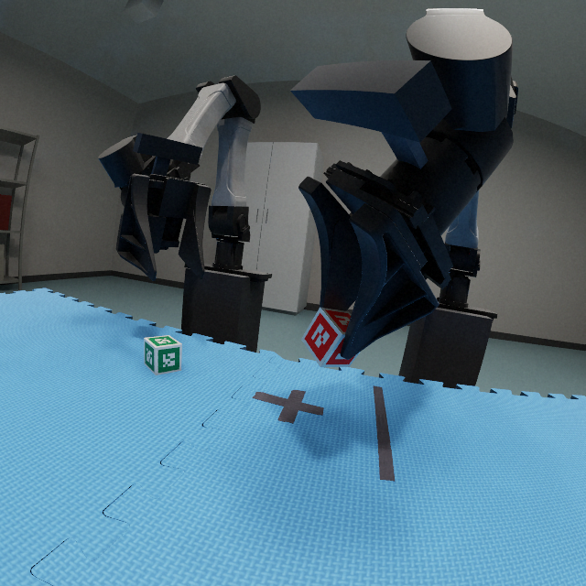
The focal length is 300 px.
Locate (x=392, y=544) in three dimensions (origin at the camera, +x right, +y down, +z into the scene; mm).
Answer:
(54, 137, 115)

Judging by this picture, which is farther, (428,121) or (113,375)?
(113,375)

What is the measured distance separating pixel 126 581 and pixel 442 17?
31.8 cm

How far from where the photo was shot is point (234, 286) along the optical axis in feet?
1.946

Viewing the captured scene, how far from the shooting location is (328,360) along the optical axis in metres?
0.215

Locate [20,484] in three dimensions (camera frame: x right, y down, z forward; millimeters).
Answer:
(-158, 111, 93)

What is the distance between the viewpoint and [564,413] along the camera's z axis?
0.255m

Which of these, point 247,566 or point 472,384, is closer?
point 247,566

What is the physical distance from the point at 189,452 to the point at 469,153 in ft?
0.886

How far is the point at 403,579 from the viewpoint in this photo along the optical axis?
0.090 meters

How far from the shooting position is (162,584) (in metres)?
0.076

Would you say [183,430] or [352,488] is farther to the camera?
[183,430]

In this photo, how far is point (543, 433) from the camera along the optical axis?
0.713ft

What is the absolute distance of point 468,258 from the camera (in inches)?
19.52

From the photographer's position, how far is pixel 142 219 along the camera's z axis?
295mm

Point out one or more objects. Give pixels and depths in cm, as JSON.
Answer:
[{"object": "green cube", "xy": [163, 350], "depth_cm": 28.7}, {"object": "red cube", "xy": [330, 335], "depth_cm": 21.3}]

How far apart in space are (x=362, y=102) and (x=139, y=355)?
34.3 cm

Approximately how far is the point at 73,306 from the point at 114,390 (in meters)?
0.346
